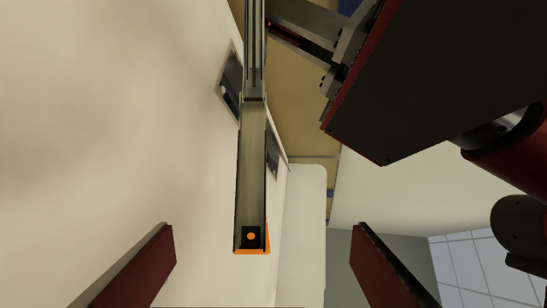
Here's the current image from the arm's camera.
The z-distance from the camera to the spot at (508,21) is 2.6 inches.
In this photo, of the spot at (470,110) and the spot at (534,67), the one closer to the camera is the spot at (534,67).
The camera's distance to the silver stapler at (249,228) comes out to 4.1 inches.
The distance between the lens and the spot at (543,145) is 3.8 inches.
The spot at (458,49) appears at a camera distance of 3.1 inches.
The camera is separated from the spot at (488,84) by 3.3 inches.
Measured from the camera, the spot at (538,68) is 2.8 inches away.
